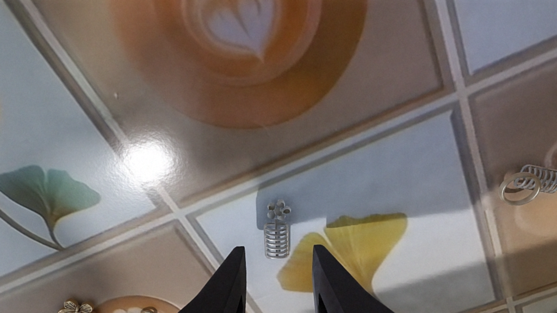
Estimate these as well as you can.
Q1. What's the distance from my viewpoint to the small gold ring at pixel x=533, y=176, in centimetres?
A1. 11.3

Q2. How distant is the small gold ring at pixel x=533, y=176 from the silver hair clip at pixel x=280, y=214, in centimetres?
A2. 8.5

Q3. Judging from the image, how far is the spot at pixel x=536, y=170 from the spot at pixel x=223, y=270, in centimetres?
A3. 10.7

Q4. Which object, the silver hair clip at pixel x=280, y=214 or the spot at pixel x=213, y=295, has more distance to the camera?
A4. silver hair clip at pixel x=280, y=214

